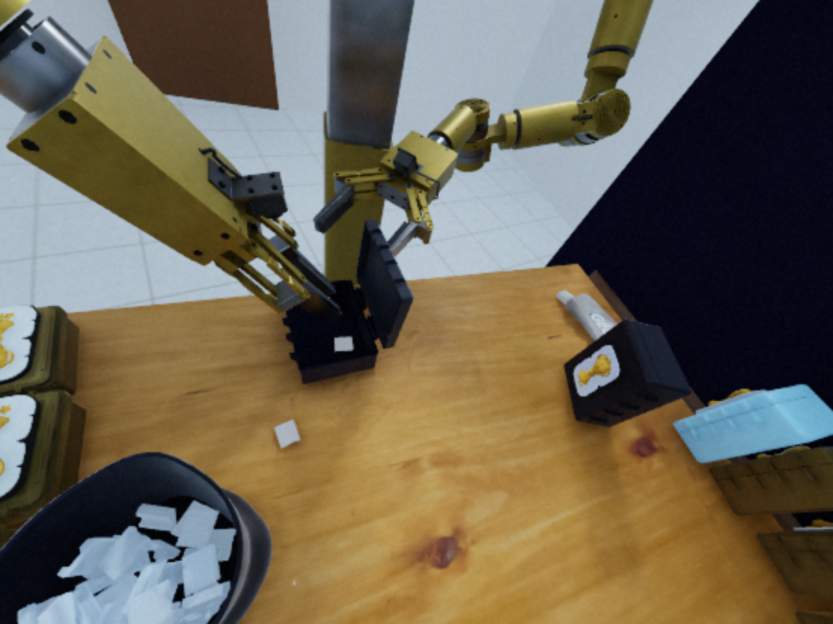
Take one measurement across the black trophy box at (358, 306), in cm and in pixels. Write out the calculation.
Actual size ≈ 15.8 cm
Edges: (299, 375), (397, 262)
Size in pixels = √((397 − 299)² + (375 − 262)²) = 150 px
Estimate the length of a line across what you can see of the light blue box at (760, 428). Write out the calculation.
Actual size ≈ 6.7 cm
Edges: (753, 392), (765, 450)
Size in pixels = √((765 − 753)² + (450 − 392)²) = 59 px
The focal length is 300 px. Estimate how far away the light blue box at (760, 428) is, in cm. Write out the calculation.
Distance from the camera = focal length × actual size / size in pixels = 300 × 6.7 / 59 = 34.1 cm
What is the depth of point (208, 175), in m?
0.19
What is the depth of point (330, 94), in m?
0.60
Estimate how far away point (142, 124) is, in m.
0.16
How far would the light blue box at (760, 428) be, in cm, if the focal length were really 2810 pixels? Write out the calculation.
Distance from the camera = focal length × actual size / size in pixels = 2810 × 6.7 / 59 = 319.1 cm
